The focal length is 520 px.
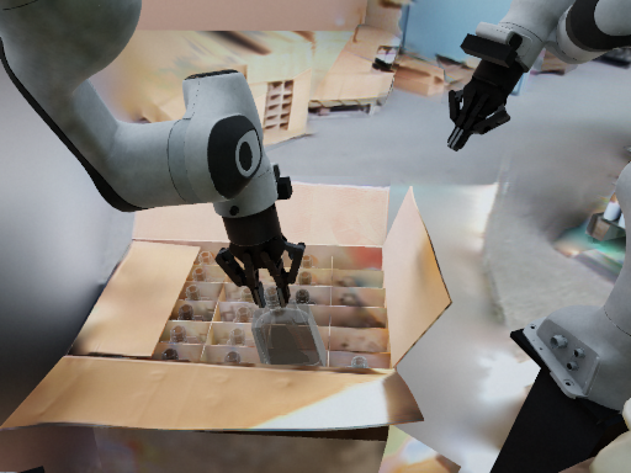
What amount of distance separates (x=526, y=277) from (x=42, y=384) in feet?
6.748

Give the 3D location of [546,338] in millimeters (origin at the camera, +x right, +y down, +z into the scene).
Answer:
(414, 182, 925)

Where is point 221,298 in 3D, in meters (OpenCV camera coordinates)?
(-0.186, 0.123, 1.022)

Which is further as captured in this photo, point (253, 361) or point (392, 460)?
point (392, 460)

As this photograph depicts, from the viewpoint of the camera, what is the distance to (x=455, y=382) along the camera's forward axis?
1725 millimetres

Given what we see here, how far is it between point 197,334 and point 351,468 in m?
0.396

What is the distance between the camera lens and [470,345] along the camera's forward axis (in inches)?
74.60

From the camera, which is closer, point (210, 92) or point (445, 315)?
point (210, 92)

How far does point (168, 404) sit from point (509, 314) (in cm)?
166.3

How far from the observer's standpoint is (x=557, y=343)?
34.32 inches

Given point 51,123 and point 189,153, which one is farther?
point 189,153

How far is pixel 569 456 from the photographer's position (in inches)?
35.16

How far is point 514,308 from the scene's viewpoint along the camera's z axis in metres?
2.114

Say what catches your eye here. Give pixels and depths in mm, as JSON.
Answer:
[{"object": "clear bottle", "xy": [272, 331], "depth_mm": 799}]

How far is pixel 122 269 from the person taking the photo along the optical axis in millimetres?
1047

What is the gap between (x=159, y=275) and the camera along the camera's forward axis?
3.399 ft

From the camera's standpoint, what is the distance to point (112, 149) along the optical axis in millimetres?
549

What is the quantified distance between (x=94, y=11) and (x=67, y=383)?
628 millimetres
